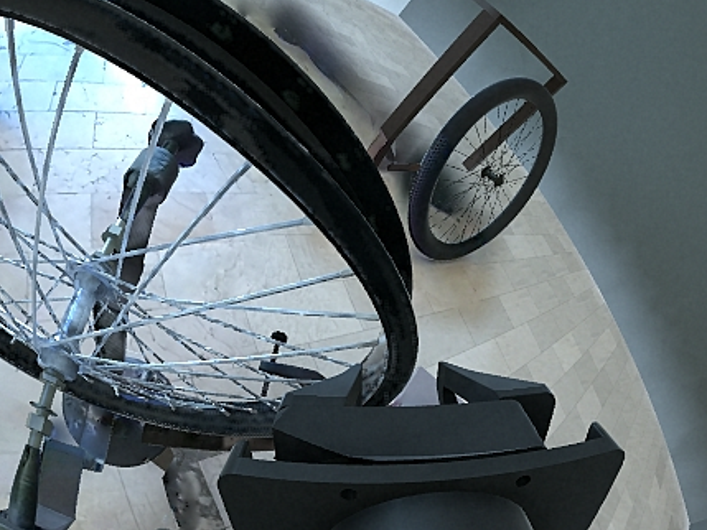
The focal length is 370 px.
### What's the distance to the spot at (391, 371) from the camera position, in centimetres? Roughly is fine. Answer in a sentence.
Its depth is about 18 cm.

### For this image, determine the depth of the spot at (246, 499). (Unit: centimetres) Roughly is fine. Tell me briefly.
Estimated at 7 cm.

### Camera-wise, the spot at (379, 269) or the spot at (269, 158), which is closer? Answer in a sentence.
The spot at (269, 158) is nearer the lens.

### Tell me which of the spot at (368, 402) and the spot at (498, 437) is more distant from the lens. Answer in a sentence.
The spot at (368, 402) is the more distant one.

